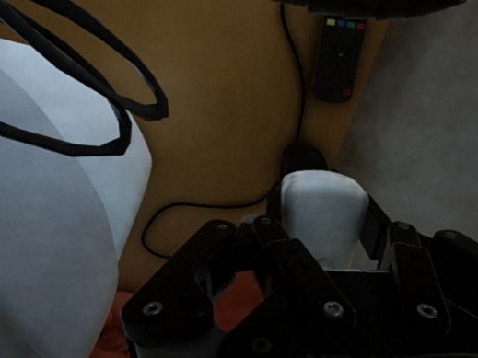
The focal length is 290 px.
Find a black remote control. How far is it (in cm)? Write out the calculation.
Location: (329, 58)
Opposite edges: (316, 54), (358, 63)
Apparent size = sqrt((358 - 316)**2 + (63 - 54)**2) = 43 px
True size ~ 4.9 cm
Distance = focal length * true size / apparent size = 290 * 4.9 / 43 = 33.0 cm
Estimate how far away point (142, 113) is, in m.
0.070
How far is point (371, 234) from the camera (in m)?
0.145
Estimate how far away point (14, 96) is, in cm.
12.9
